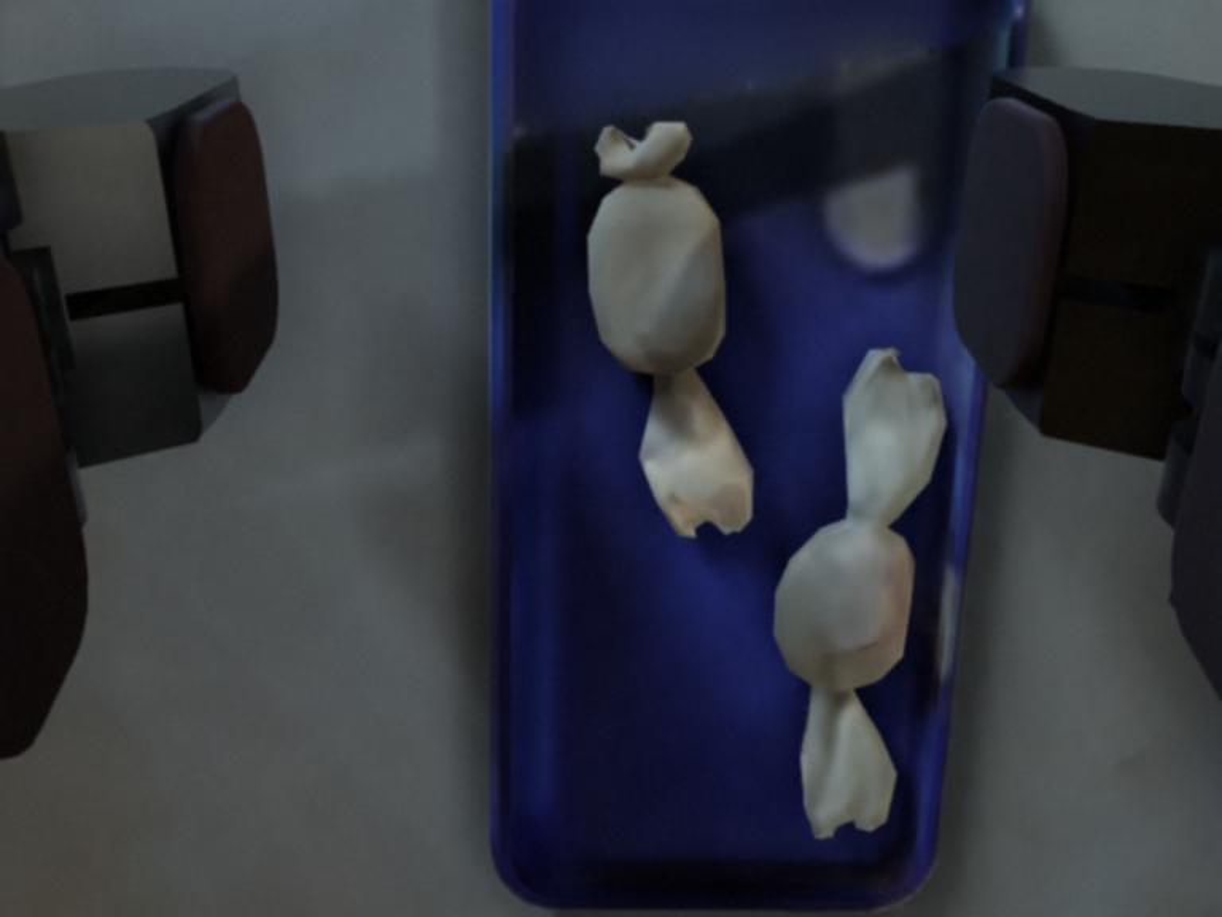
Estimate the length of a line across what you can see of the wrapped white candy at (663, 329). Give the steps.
Real size: about 6.2 cm
Edge pixels: (638, 142), (691, 536)
Apparent size = sqrt((691 - 638)^2 + (536 - 142)^2) = 398 px
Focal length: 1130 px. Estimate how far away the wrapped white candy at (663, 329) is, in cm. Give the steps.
Depth = focal length * real size / apparent size = 1130 * 6.2 / 398 = 17.6 cm
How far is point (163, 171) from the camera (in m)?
0.109
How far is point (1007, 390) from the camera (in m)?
0.132
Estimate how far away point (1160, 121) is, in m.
0.106
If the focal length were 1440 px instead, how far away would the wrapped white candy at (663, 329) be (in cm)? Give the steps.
Depth = focal length * real size / apparent size = 1440 * 6.2 / 398 = 22.4 cm
